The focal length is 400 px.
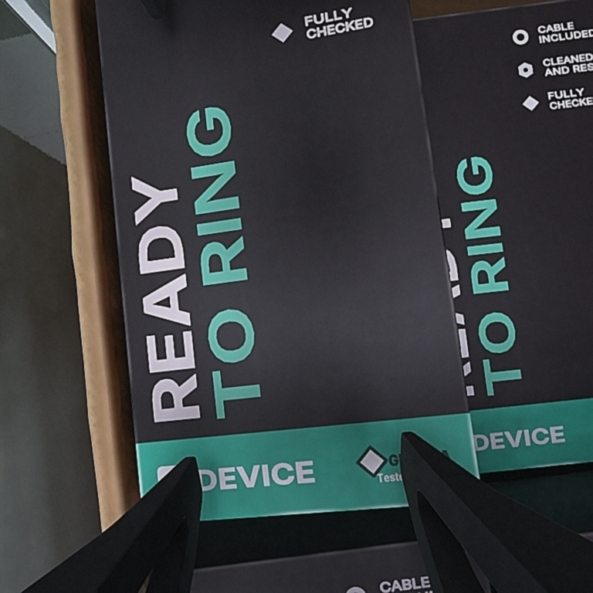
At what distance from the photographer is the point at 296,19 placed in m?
0.13

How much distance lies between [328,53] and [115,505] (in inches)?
6.36

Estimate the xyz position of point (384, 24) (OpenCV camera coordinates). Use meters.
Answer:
(0.028, -0.086, 0.126)

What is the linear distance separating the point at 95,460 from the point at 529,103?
221 mm

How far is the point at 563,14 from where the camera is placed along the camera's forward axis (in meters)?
0.17

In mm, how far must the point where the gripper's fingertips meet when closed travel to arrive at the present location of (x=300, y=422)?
14

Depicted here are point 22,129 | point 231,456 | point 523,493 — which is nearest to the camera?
point 231,456

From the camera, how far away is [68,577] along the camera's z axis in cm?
6.2

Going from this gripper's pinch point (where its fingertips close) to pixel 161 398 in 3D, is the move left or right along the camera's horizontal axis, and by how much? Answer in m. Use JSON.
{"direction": "left", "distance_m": 0.044}

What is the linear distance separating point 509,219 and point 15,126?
0.760 ft

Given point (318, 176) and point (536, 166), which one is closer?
point (318, 176)

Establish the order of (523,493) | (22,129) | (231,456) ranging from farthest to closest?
(22,129) → (523,493) → (231,456)

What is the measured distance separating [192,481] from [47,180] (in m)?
0.18

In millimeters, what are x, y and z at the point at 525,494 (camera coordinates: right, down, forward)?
(86, 74, 149)

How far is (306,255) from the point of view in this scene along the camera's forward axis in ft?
0.41

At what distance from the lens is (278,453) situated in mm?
122

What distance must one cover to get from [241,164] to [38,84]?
6.60 inches

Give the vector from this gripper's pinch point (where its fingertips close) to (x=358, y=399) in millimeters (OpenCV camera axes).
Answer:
(18, -15, 10)

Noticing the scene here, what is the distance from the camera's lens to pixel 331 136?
126 mm

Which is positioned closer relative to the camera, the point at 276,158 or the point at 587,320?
the point at 276,158

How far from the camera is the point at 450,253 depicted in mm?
168

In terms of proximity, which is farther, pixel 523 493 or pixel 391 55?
pixel 523 493

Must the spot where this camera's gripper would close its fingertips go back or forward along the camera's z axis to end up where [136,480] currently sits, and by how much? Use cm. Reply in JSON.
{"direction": "forward", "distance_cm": 2.9}

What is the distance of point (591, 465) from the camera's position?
0.16 meters

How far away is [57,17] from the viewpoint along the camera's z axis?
14.2 centimetres

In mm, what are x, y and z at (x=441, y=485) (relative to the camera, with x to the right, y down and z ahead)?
(29, 38, 80)

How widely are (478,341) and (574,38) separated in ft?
0.45
